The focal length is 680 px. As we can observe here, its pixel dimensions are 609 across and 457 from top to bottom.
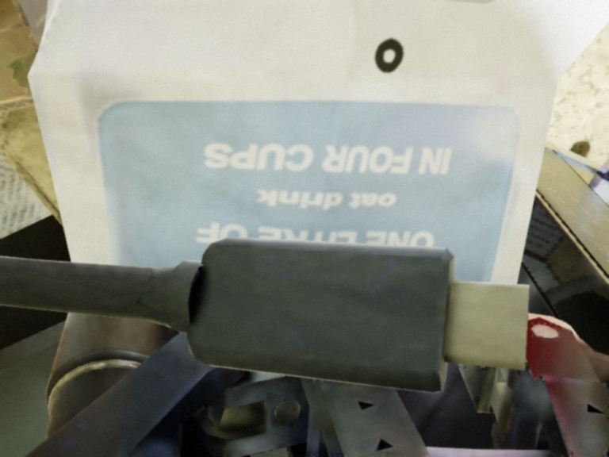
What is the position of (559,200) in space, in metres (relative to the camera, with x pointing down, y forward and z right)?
(-0.017, 0.403, 0.150)

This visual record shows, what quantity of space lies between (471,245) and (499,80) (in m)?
0.03

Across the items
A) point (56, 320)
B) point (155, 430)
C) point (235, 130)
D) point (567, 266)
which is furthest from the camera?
point (56, 320)

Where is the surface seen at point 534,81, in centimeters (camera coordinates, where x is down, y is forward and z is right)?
(-2.6, 12.1, 4.1)

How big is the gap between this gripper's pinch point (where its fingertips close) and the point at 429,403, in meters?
0.27

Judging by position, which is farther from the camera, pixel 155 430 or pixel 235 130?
pixel 235 130

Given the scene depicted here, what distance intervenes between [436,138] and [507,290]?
0.06 meters

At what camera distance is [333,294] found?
7.0cm

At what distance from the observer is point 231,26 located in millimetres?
111

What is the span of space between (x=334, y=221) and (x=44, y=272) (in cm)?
6.1

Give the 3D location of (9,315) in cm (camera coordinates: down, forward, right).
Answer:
(10.0, 78.3, -33.9)

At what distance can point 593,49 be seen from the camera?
52.2 centimetres

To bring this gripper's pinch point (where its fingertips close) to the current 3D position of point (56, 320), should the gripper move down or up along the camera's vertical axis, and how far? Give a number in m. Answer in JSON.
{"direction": "down", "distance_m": 0.083}

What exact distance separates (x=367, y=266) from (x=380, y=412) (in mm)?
35

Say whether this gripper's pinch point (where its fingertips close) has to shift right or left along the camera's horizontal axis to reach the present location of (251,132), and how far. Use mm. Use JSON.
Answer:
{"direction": "left", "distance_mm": 31}

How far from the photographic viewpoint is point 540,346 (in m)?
0.12

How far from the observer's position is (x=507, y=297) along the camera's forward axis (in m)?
0.07

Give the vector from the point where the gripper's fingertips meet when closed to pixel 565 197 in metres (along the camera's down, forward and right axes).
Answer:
(-0.034, 0.240, 0.137)

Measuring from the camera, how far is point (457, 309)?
6.7 cm

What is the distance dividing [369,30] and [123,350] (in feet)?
0.89

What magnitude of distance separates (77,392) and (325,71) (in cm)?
26.5

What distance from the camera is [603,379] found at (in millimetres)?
125

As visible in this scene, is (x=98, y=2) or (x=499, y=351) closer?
(x=499, y=351)

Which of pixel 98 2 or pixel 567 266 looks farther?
pixel 567 266

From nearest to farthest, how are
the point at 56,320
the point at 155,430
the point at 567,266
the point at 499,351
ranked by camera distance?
the point at 499,351
the point at 155,430
the point at 567,266
the point at 56,320

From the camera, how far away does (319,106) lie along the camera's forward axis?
121mm

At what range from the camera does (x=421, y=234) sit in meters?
0.13
